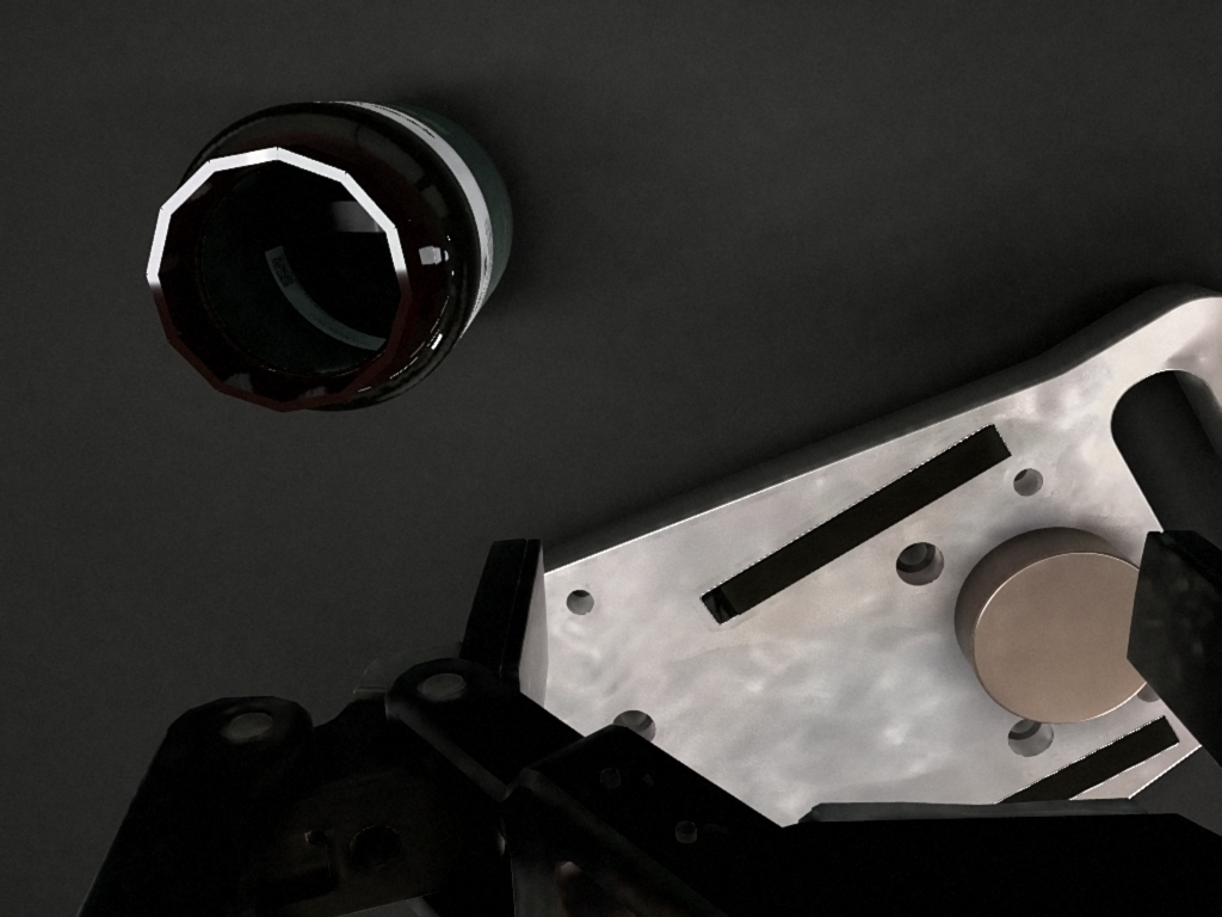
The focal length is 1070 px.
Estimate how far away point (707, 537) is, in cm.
31.0
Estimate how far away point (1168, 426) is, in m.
0.319
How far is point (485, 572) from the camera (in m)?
0.142
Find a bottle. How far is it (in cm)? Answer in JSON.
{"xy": [347, 237], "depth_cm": 30.3}
